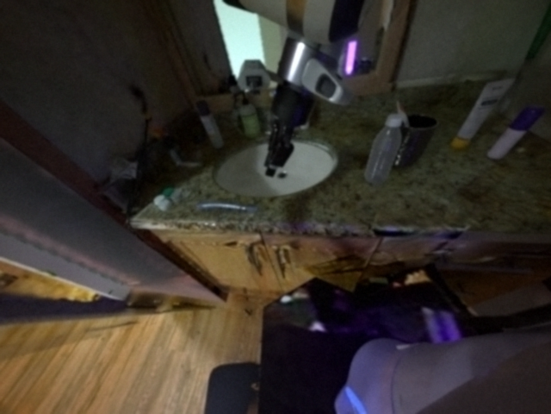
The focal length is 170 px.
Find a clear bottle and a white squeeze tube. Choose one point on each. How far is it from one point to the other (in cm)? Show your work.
Clear bottle: pixel (379, 175), depth ≈ 42.8 cm
White squeeze tube: pixel (488, 95), depth ≈ 40.8 cm
Difference across the image ≈ 30.4 cm
Depth difference = 42.8 − 40.8 = 2.0 cm
Straight-line distance = √(difference across the image² + depth difference²) = √(30.4² + 2.0²) = 30.5 cm
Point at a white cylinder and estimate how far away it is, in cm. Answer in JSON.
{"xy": [502, 143], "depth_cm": 42.5}
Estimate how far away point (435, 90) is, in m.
0.627
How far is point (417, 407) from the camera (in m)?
0.122
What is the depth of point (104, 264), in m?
0.865
